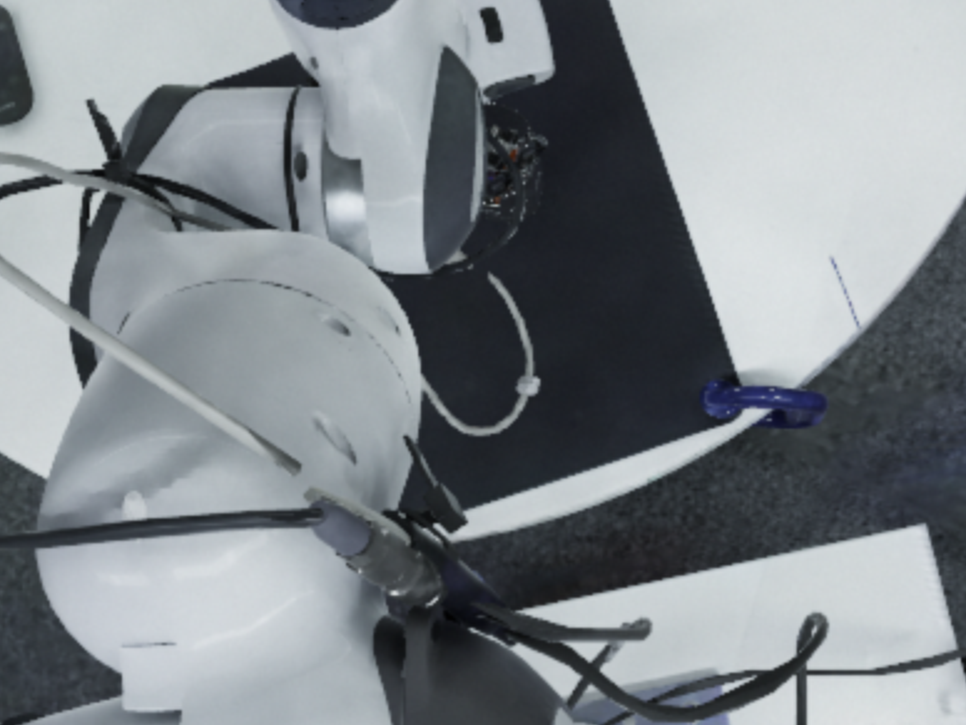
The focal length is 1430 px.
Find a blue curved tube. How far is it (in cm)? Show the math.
Location: (723, 402)
Edges: (700, 398), (823, 413)
Apparent size = √((823 − 700)² + (413 − 398)²) = 124 px
True size ≈ 9.9 cm
Depth = focal length × true size ÷ apparent size = 1430 × 9.9 ÷ 124 = 114.2 cm
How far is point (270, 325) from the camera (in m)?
0.45
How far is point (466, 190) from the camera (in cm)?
70.5
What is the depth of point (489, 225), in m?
1.20
